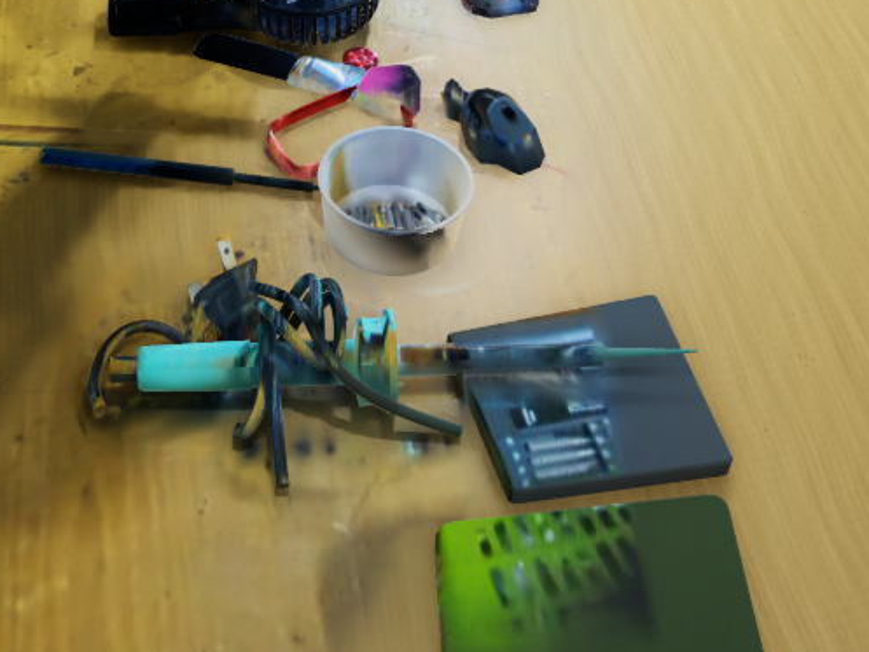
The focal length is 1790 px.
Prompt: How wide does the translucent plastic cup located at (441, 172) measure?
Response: 6.5 cm

